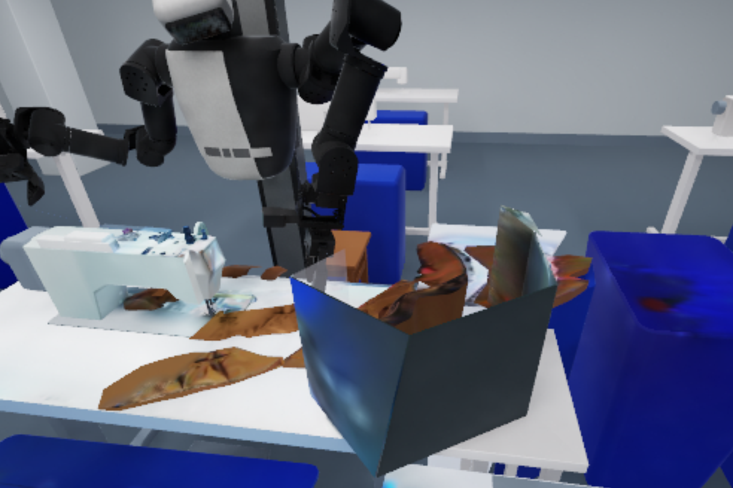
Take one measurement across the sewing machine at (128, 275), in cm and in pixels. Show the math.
Real size ≈ 26.2 cm
Edge pixels: (128, 226), (129, 331)
Apparent size = √((129 − 128)² + (331 − 226)²) = 105 px
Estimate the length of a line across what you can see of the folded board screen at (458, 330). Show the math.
Real size ≈ 44.4 cm
Edge pixels: (308, 381), (553, 299)
Apparent size = √((553 − 308)² + (381 − 299)²) = 258 px
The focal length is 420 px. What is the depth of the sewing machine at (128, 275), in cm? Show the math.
Depth = focal length × real size / apparent size = 420 × 26.2 / 105 = 104.8 cm
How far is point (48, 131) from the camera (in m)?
1.18
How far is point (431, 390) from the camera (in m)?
0.64
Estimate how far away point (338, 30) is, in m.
0.73
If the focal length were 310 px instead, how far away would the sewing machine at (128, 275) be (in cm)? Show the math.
Depth = focal length × real size / apparent size = 310 × 26.2 / 105 = 77.4 cm
